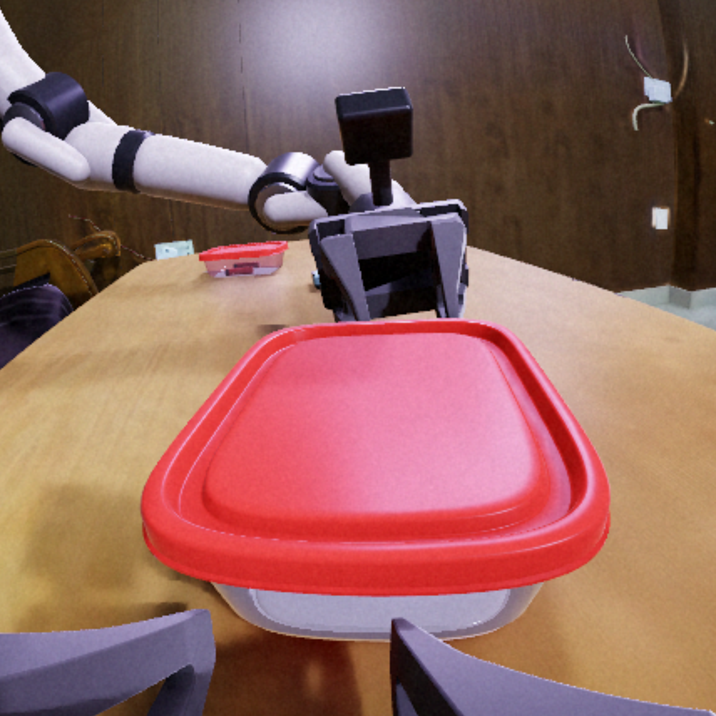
Along the approach vector, what's the offset from the TCP to the red lid at (432,459) in millimeters?

26

If the end effector should aim straight at the red lid at (432,459), what in-plane move is needed in millimeters? Positive means right and down.

(32, -37)

Identify whether the spot at (136,571) is left or right of the gripper in the image.

left

Is the spot at (663,634) to your left, gripper-wise?

no

